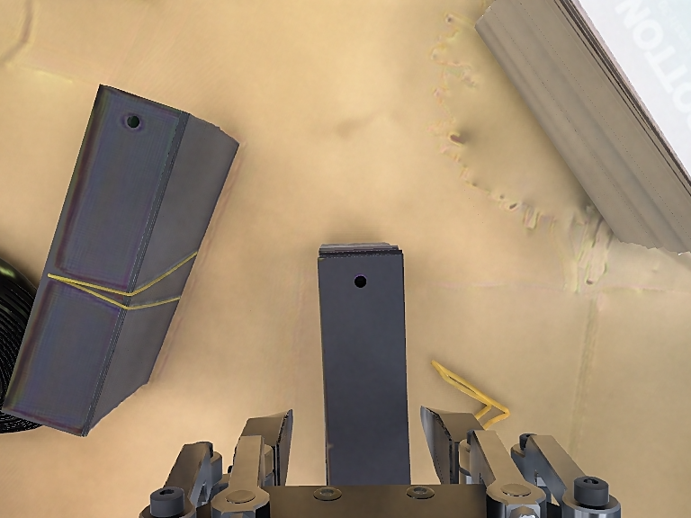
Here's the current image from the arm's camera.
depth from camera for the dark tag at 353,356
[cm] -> 23.0 cm
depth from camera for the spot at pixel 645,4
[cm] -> 19.3 cm
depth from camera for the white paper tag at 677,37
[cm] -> 19.4 cm
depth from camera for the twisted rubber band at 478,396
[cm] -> 30.7 cm
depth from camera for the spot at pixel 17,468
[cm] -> 31.0 cm
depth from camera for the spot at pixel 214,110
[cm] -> 30.1 cm
